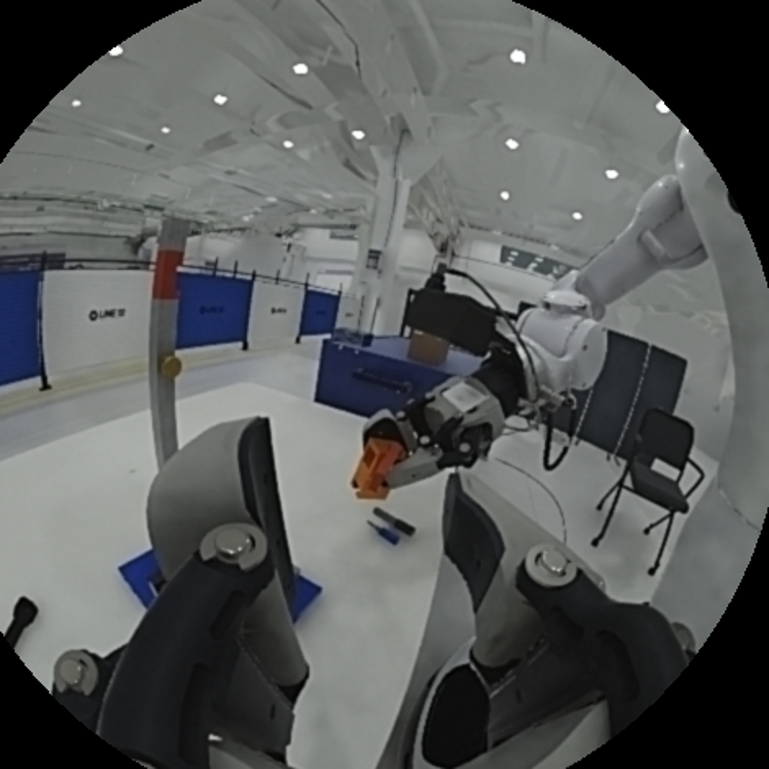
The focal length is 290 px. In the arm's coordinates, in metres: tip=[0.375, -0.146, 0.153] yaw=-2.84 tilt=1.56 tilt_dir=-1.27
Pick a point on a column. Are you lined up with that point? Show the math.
Column: pixel (164, 416)
Spot straight below the gripper: (317, 683)
Error right in the image ≈ -0.128 m
Error up in the image ≈ 0.081 m
Image right, in the arm's axes = (cos(yaw), sin(yaw)) = (cos(-2.84), sin(-2.84)) = (-0.955, -0.297)
Image up, in the arm's axes = (-sin(yaw), cos(yaw)) = (0.297, -0.955)
Move = error right × image right + error up × image up = -0.128 × (-0.955, -0.297) + 0.081 × (0.297, -0.955) = (0.146, -0.039) m
Goal = tip + move = (0.375, -0.146) + (0.146, -0.039) = (0.521, -0.185) m
Length of the move = √(0.146² + (-0.039)²) = 0.151 m
Lined up (within 0.02 m)? 0.151 ≥ 0.02, so no
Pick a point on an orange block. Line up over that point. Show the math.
Orange block: pixel (365, 476)
Spot straight below the gripper: (317, 683)
Error right in the image ≈ 0.018 m
Error up in the image ≈ 0.141 m
Image right, in the arm's axes = (cos(yaw), sin(yaw)) = (cos(-2.84), sin(-2.84)) = (-0.955, -0.297)
Image up, in the arm's axes = (-sin(yaw), cos(yaw)) = (0.297, -0.955)
Move = error right × image right + error up × image up = 0.018 × (-0.955, -0.297) + 0.141 × (0.297, -0.955) = (0.025, -0.140) m
Goal = tip + move = (0.375, -0.146) + (0.025, -0.140) = (0.400, -0.286) m
Length of the move = √(0.025² + (-0.140)²) = 0.142 m
Lined up to begin with (within 0.02 m)? 0.142 ≥ 0.02, so no
